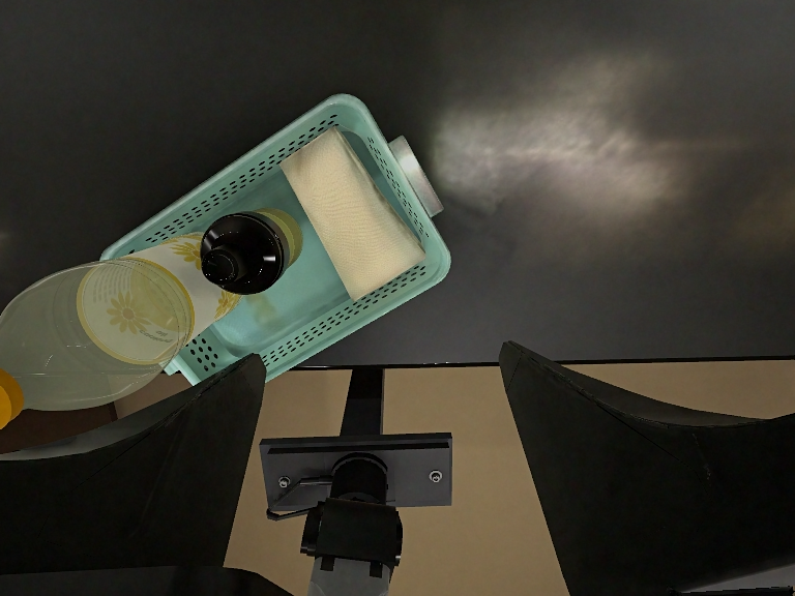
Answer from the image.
Q: How far must the jaws travel forward to reach the level of the black dispenser lid at pixel <253, 254>?
A: approximately 15.3 cm
Q: The large clear bottle at pixel <69, 332>: how far in front of the fingers, along the direction the hand points?
A: approximately 4.9 cm
Q: Lateral shift needed to align the end effector with the large clear bottle at pixel <69, 332>?
A: left: 16.0 cm
